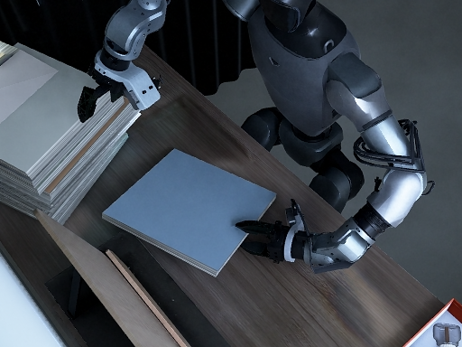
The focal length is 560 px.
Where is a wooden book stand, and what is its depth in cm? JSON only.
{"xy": [86, 258], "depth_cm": 83.2}
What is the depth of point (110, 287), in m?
0.82
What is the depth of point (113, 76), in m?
0.91
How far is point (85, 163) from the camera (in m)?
1.11
